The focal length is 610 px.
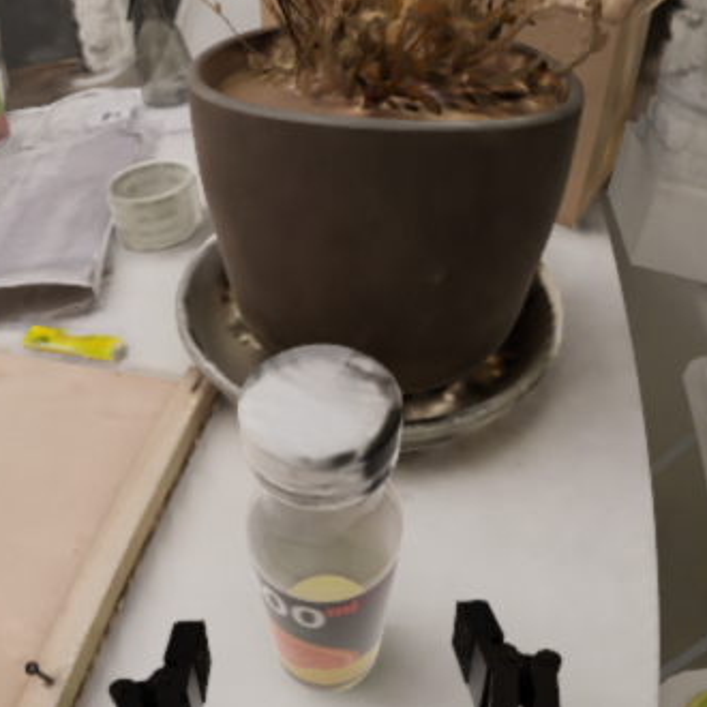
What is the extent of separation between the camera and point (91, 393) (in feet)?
1.315

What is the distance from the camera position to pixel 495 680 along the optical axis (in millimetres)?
125

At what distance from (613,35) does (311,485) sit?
19.16 inches

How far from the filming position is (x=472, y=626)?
145mm

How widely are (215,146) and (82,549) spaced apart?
236mm

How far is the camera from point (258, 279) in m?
0.338

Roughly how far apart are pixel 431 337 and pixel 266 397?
0.204 metres

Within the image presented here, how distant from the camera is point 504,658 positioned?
0.132 metres

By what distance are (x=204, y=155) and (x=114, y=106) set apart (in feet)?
2.008

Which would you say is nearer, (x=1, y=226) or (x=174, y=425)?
(x=174, y=425)

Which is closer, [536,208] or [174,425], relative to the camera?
[536,208]

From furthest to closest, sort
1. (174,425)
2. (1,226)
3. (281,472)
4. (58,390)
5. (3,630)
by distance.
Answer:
1. (1,226)
2. (58,390)
3. (174,425)
4. (3,630)
5. (281,472)

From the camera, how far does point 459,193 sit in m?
0.270

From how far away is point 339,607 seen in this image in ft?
0.586

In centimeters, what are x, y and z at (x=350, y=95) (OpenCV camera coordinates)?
(0.0, -13.5, 29.7)

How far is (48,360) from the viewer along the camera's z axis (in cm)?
42.5

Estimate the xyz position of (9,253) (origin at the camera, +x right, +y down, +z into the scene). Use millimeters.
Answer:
(-302, -100, 478)
